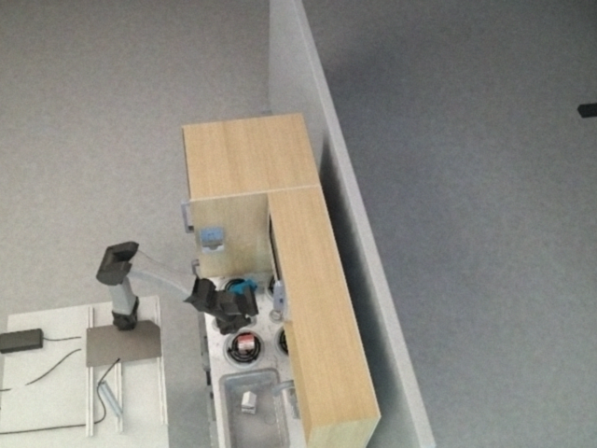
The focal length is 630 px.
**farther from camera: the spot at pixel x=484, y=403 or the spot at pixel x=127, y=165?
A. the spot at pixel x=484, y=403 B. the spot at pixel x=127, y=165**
B.

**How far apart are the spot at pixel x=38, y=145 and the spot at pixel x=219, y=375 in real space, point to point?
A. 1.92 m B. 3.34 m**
A.

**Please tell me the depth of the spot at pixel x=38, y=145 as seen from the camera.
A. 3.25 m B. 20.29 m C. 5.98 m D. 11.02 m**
A.

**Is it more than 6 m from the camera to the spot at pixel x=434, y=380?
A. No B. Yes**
A.

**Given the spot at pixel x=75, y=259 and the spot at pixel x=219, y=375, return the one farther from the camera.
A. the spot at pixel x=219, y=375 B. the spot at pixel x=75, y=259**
B.

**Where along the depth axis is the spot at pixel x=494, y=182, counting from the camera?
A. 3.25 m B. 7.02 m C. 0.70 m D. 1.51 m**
A.

